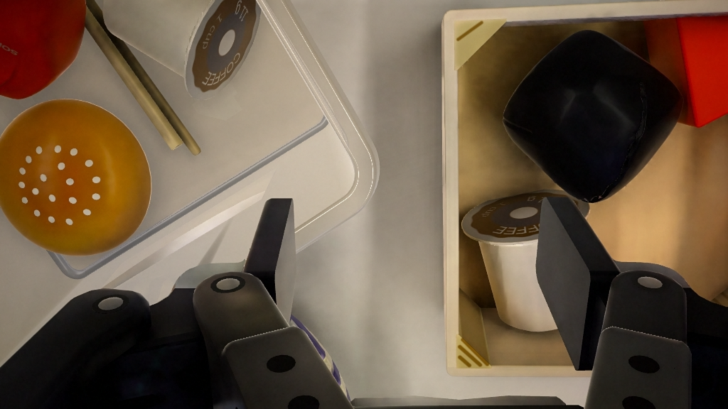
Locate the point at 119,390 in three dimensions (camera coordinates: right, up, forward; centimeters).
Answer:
(-3.9, -3.0, 11.1)

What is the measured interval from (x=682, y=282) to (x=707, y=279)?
7.66 inches

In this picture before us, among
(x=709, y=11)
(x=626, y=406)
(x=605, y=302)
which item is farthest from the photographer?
(x=709, y=11)

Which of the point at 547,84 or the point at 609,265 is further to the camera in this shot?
the point at 547,84

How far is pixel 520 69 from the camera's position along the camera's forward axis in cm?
28.7

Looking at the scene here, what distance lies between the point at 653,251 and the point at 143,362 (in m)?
0.25

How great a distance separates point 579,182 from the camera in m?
0.25

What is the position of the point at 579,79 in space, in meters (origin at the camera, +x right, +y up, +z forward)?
(0.073, 0.043, 0.234)

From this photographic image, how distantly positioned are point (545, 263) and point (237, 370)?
0.09m

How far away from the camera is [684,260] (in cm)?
29.8

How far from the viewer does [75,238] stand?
30.3 centimetres

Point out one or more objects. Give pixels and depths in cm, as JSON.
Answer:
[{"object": "toy bun", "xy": [68, 153], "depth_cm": 29.1}]

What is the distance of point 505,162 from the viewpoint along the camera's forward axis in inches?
11.65

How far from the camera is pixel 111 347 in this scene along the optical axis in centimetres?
10.4

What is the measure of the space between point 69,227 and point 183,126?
6.6 centimetres

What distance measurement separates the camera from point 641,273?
0.394ft

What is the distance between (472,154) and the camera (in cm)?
29.6

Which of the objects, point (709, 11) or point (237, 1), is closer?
point (709, 11)
